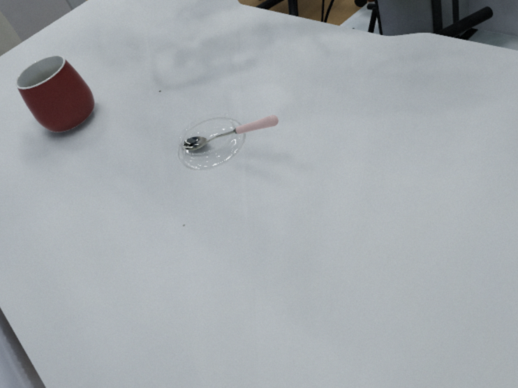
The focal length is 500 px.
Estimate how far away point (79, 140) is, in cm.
74.5
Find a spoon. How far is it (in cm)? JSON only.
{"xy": [191, 142], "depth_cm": 64.6}
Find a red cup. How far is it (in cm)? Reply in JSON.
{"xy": [50, 97], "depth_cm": 72.2}
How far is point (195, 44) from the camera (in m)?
0.847
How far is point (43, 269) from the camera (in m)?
0.574
